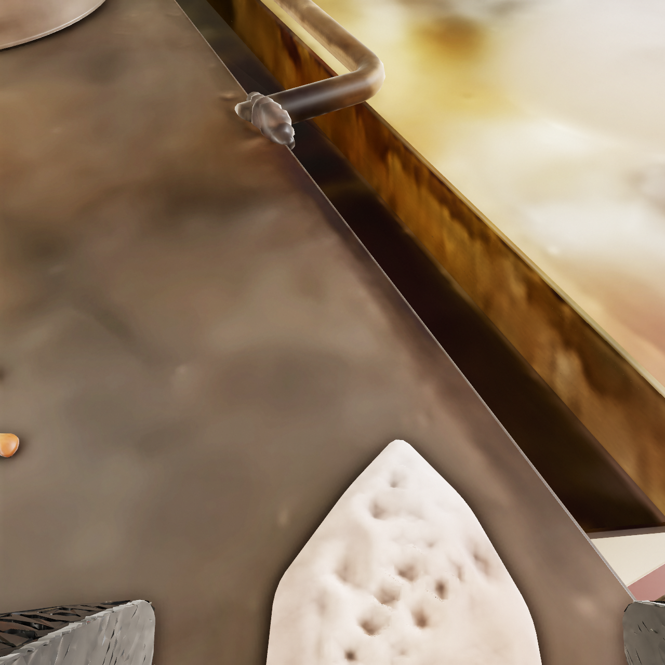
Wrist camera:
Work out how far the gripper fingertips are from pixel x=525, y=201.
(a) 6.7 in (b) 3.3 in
a
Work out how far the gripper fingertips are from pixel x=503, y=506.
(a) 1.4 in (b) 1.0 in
a
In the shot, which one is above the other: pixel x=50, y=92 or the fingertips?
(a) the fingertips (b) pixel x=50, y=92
b
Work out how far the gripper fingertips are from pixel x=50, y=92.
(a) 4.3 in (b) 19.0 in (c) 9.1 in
c
